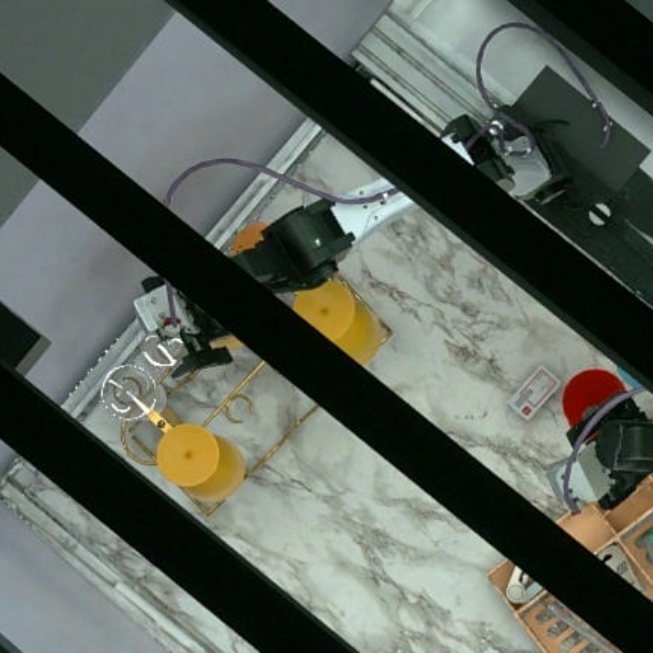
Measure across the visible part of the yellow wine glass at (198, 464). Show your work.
Physical span: about 7.8 cm
Edge pixels: (186, 491), (214, 433)
Span in the image = sqrt((214 - 186)^2 + (491 - 433)^2) = 64 px
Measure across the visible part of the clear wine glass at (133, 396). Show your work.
Physical span: about 6.8 cm
Edge pixels: (133, 364), (133, 421)
Span in the image = 421 - 364 = 57 px
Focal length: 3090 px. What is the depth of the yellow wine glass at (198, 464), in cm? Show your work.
Depth = focal length * physical span / span in the image = 3090 * 7.8 / 64 = 376.6 cm
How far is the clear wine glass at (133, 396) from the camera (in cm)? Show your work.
Depth = focal length * physical span / span in the image = 3090 * 6.8 / 57 = 368.6 cm
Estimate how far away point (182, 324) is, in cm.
353.0
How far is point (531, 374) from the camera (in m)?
4.042
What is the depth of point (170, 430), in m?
3.698
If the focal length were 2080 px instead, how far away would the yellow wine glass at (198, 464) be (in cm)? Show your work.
Depth = focal length * physical span / span in the image = 2080 * 7.8 / 64 = 253.5 cm
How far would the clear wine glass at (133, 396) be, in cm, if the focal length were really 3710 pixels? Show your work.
Depth = focal length * physical span / span in the image = 3710 * 6.8 / 57 = 442.6 cm
